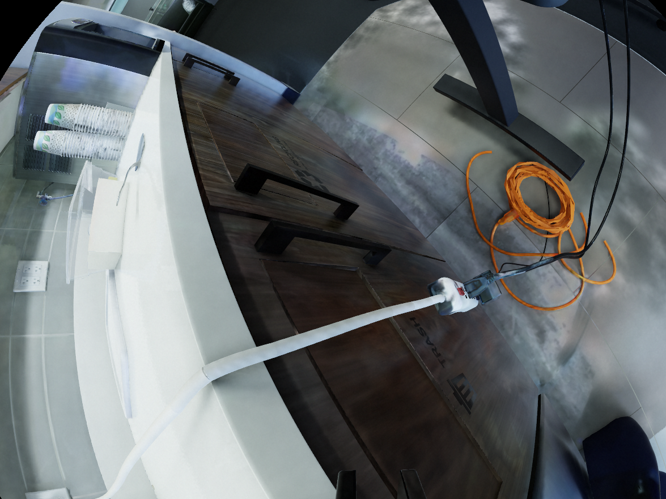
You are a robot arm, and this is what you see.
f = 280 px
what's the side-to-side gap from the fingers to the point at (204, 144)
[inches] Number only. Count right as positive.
-8.7
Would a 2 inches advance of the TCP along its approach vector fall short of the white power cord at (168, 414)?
No
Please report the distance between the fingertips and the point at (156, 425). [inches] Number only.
5.2
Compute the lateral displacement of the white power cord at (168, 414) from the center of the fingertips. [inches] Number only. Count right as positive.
-4.6
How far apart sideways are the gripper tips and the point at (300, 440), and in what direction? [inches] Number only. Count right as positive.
-1.6
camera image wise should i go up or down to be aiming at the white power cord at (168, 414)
up
